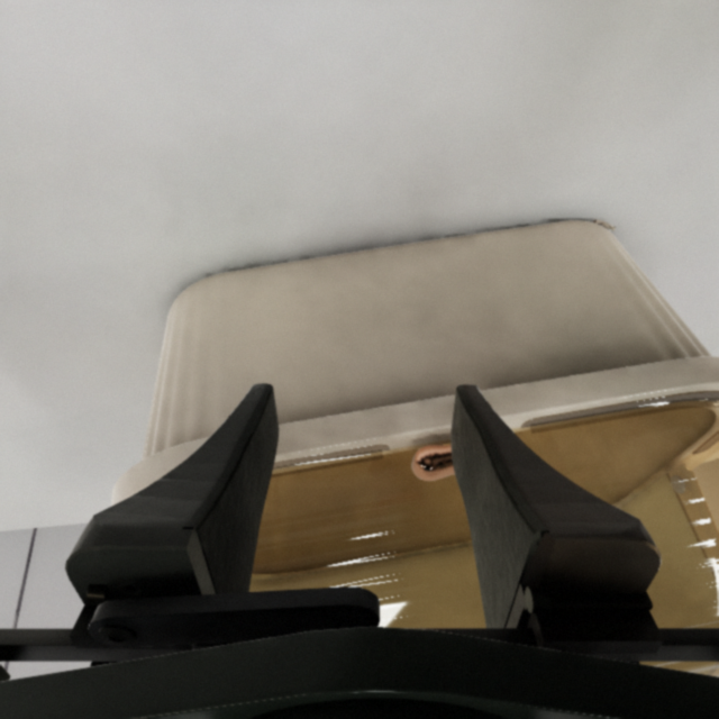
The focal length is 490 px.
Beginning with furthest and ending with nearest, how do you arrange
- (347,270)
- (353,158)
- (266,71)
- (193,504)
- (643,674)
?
1. (347,270)
2. (353,158)
3. (266,71)
4. (193,504)
5. (643,674)

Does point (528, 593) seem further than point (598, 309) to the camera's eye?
No

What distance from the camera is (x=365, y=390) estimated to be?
9.18 inches

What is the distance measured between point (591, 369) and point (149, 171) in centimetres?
23.4

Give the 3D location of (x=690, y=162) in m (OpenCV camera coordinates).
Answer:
(0.194, -0.116, 0.286)

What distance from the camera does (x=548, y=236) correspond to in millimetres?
292

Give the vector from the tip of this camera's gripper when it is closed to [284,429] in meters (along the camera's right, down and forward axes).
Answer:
(-0.034, 0.013, 0.049)

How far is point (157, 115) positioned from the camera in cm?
21.6

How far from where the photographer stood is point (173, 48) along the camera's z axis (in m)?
0.196

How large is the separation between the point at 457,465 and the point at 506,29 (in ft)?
0.616

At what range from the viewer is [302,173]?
0.251 meters

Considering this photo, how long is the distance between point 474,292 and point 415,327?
0.041 metres

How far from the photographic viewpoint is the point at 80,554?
0.283ft

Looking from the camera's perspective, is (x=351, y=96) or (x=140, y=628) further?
(x=351, y=96)

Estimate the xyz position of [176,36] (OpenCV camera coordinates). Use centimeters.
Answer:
(-7.2, -12.8, 19.2)

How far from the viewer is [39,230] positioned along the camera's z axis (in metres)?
0.254

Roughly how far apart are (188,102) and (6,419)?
31.7cm

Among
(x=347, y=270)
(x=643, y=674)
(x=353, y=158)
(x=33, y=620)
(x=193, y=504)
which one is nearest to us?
(x=643, y=674)

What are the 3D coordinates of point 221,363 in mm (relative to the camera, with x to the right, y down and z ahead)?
(-70, 2, 249)

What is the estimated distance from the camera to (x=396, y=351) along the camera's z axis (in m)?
0.246

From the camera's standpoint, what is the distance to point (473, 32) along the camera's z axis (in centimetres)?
20.8

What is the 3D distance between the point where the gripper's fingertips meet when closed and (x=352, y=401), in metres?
0.071

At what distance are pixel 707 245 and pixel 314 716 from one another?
1.332 ft

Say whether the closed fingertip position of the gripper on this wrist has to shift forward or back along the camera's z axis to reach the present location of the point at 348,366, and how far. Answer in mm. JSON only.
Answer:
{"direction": "forward", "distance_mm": 83}

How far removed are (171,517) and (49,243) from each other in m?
0.232

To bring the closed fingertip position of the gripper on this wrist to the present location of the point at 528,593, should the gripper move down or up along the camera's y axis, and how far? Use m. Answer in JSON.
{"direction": "down", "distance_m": 0.028}

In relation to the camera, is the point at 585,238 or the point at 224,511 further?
the point at 585,238
